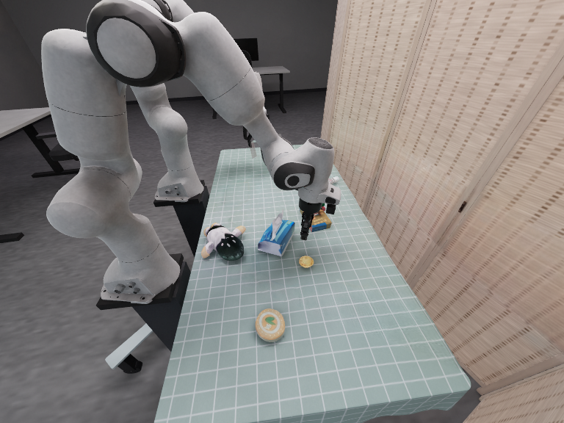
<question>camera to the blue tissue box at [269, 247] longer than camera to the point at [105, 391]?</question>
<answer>No</answer>
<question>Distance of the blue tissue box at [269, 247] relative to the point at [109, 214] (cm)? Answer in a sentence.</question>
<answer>I'd say 47.1cm.</answer>
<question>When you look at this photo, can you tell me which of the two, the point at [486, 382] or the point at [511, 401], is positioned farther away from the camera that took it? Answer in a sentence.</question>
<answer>The more distant is the point at [486, 382].</answer>
